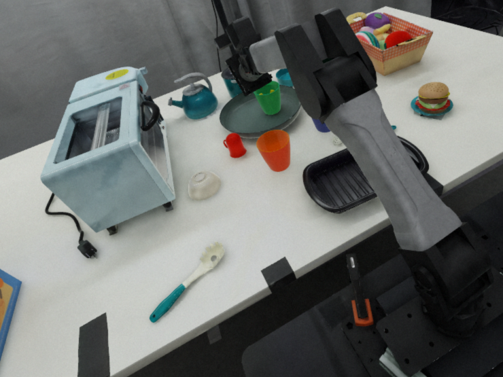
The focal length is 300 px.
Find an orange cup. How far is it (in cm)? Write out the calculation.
Pixel: (270, 146)
Edges: (273, 130), (273, 170)
Span in pixels = 170 - 130 = 40 px
Real span ~ 9.5 cm
Depth = focal length * real span / span in pixels = 300 * 9.5 / 40 = 71.2 cm
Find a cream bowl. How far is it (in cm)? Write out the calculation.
Pixel: (197, 183)
Edges: (188, 185), (220, 185)
Span in pixels = 220 - 188 = 32 px
Real span ~ 7.5 cm
Depth = focal length * real span / span in pixels = 300 * 7.5 / 32 = 70.3 cm
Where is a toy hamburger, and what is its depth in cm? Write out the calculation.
Pixel: (433, 94)
Edges: (432, 82), (432, 114)
Span in pixels = 114 - 82 = 32 px
Real span ~ 7.9 cm
Depth = focal length * real span / span in pixels = 300 * 7.9 / 32 = 74.1 cm
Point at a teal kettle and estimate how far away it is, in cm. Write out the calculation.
Pixel: (200, 100)
Edges: (174, 105), (212, 88)
Span in pixels = sqrt((212 - 174)**2 + (105 - 88)**2) = 42 px
Real span ~ 13.5 cm
Depth = focal length * real span / span in pixels = 300 * 13.5 / 42 = 96.4 cm
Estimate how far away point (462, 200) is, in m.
1.446
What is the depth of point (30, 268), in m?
0.661
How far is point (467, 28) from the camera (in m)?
1.065
